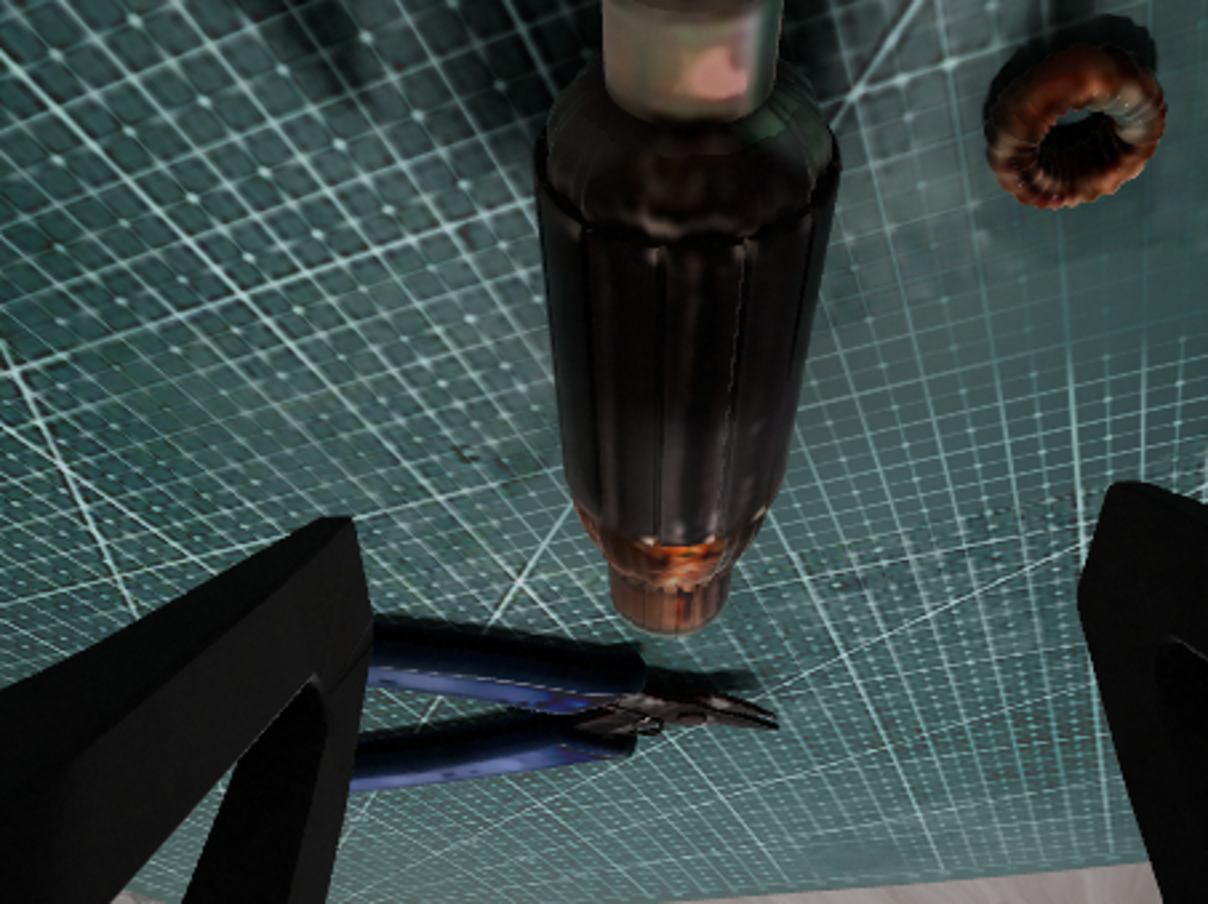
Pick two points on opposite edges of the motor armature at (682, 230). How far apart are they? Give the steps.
Physical span ≈ 2.7 cm
Opposite edges: (539, 230), (832, 230)
Span in pixels = 832 − 539 = 293 px
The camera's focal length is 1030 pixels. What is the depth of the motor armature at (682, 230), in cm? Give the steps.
Depth = focal length × physical span ÷ span in pixels = 1030 × 2.7 ÷ 293 = 9.5 cm
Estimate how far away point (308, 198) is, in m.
0.121
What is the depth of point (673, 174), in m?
0.087
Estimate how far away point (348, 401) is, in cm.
15.0
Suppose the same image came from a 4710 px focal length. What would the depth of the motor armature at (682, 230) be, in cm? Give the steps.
Depth = focal length × physical span ÷ span in pixels = 4710 × 2.7 ÷ 293 = 43.4 cm
